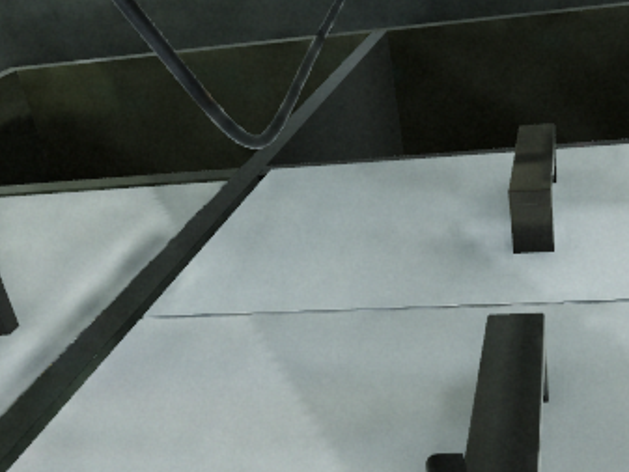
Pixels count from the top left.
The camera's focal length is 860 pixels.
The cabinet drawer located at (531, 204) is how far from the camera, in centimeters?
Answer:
31.6 cm
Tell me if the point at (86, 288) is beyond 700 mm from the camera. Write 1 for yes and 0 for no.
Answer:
0
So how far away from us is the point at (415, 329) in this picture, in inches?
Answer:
11.2 in
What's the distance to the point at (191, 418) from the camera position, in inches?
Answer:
10.2 in
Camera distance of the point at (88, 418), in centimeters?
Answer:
27.0 cm
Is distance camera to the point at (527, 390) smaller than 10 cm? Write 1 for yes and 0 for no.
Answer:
0
